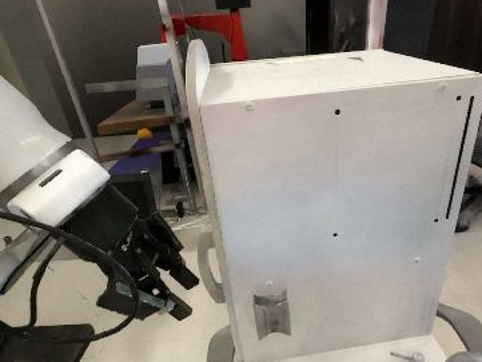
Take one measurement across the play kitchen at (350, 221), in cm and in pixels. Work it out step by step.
True span ≈ 28.9 cm
Endpoints: (219, 221), (456, 221)
Apparent span = 456 - 219 = 237 px
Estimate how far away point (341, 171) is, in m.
0.35
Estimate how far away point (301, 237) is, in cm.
38.6
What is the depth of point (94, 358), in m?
1.48
